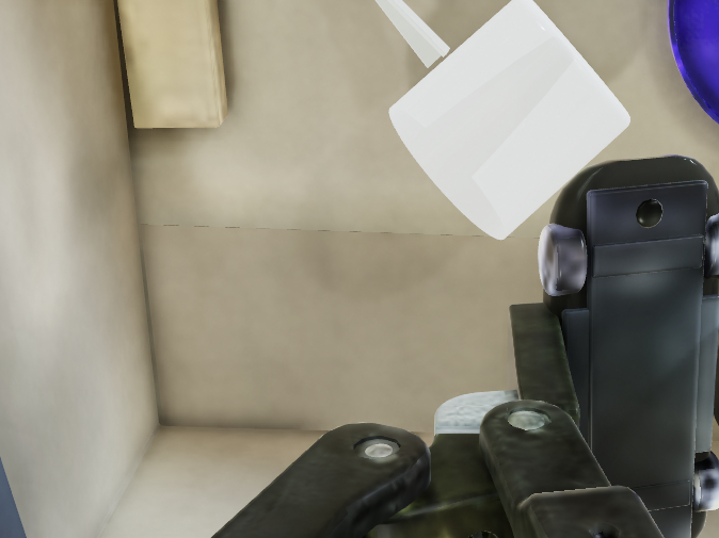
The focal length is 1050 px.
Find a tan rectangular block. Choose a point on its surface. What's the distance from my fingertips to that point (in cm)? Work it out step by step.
Where the fingertips would meet: at (631, 355), depth: about 17.4 cm
Tan rectangular block: at (158, 65), depth: about 28.8 cm
Forward = object depth - fingertip depth = 28.8 - 17.4 = 11.4 cm
Right of the fingertips: about -11.0 cm
Down from the fingertips: about -7.8 cm
Straight-line distance = sqrt(forward^2 + right^2 + down^2) = sqrt(11.4^2 + (-11.0)^2 + (-7.8)^2) = 17.7 cm
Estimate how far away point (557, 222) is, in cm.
15.7
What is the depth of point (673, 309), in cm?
16.2
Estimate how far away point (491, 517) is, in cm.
12.5
